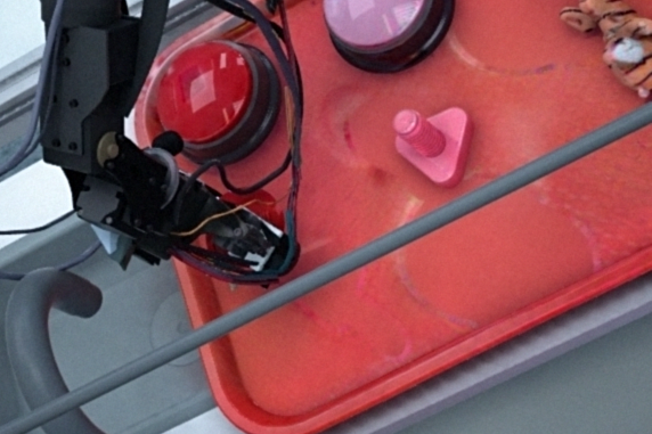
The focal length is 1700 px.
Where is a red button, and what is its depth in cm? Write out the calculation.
Position in the image: (239, 106)
Endpoints: (186, 50), (256, 150)
Size in pixels = √((256 - 186)² + (150 - 50)²) = 122 px
Real size ≈ 8.3 cm
Distance = focal length × real size / size in pixels = 1700 × 8.3 / 122 = 115.7 cm
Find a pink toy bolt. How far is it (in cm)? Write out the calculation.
Position in the image: (439, 152)
Endpoints: (397, 150), (470, 147)
Size in pixels = √((470 - 397)² + (150 - 147)²) = 73 px
Real size ≈ 4.5 cm
Distance = focal length × real size / size in pixels = 1700 × 4.5 / 73 = 104.8 cm
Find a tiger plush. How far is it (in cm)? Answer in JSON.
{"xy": [624, 37], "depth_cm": 99.4}
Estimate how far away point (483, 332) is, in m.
0.994
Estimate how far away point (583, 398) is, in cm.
110.0
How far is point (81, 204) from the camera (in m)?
0.936
